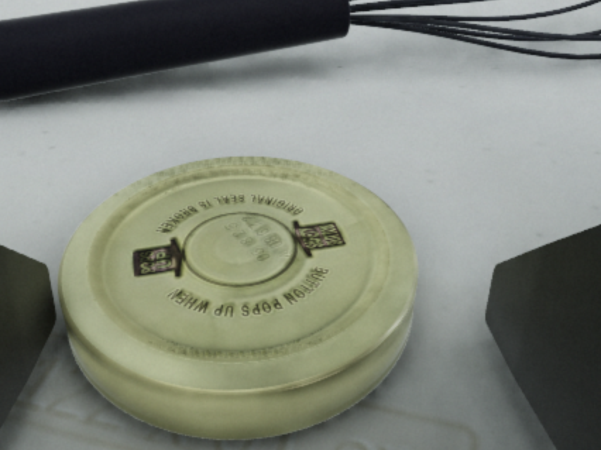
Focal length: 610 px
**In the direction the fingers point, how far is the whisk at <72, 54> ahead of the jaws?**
Estimated 91 millimeters.

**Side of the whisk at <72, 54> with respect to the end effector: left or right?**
Looks like left.

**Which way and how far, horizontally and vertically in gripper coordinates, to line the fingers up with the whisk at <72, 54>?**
Shift 57 millimeters left and 18 millimeters up.

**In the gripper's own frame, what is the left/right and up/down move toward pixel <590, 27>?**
Move the gripper 128 millimeters right and 12 millimeters up.

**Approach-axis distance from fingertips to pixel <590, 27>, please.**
Roughly 156 millimeters.

